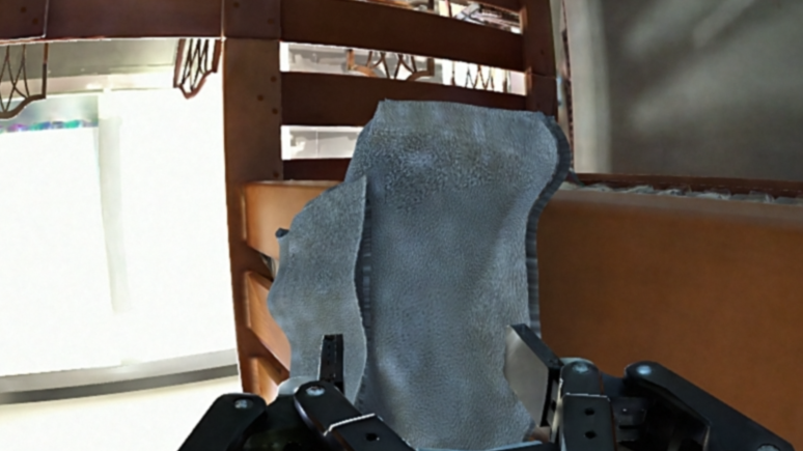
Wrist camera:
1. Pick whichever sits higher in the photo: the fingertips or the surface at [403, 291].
the surface at [403, 291]
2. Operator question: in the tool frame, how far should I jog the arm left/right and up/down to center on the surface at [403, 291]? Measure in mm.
right 18 millimetres and down 38 millimetres
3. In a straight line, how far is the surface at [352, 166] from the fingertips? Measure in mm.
270 millimetres
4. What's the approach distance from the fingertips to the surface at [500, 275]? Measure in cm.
8.3 centimetres
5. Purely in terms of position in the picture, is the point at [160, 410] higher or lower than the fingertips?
lower
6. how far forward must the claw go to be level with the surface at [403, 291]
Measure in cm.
18.2 centimetres
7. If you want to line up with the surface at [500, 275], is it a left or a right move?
right
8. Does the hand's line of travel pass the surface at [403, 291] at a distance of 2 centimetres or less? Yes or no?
no
